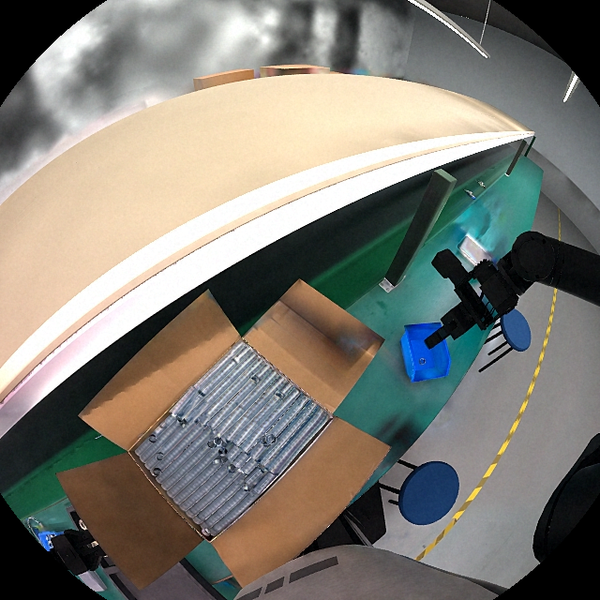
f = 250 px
From the camera's point of view, which is nearer: the open cardboard box at <194, 367> or point <260, 191>?

point <260, 191>

I'd like the distance from the camera to the stool at <439, 481>.

66.1 cm

distance camera point <371, 525>

68.1 cm

Quick check: how far is the open cardboard box at <194, 367> from the stool at <439, 481>?

96.6 cm

Let me know the depth of point <531, 397>.

118.8 cm

